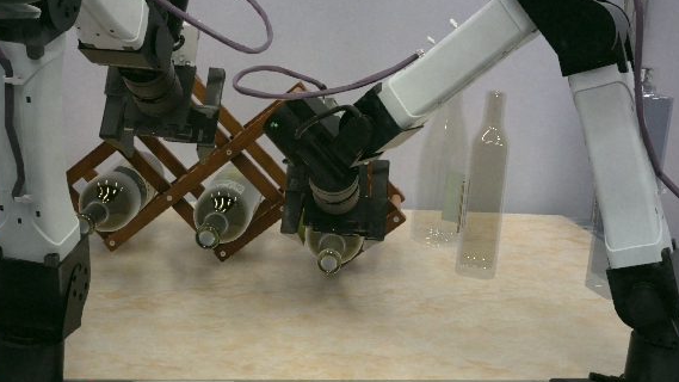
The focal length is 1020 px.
Taking depth into account, the clear glass bottle at (492, 136) and the spot at (399, 337) are 0.34m apart.
The camera's distance to the spot at (154, 67) comes out to 1.05m.
The actual distance between the spot at (622, 37) and the spot at (554, 71) is close to 0.80m.
